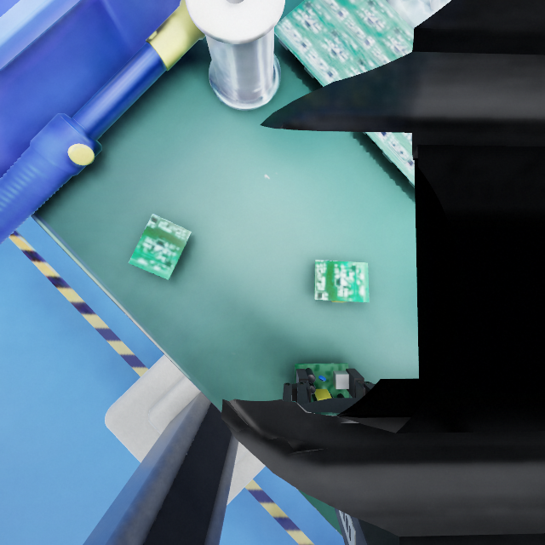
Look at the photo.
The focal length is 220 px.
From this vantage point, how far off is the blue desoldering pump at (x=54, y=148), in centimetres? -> 17.8cm
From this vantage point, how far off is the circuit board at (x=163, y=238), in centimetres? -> 19.2cm
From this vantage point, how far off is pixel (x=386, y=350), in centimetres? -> 20.7cm
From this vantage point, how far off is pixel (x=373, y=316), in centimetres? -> 20.8cm
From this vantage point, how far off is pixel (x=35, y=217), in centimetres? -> 20.8cm
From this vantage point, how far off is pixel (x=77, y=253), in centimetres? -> 20.7cm
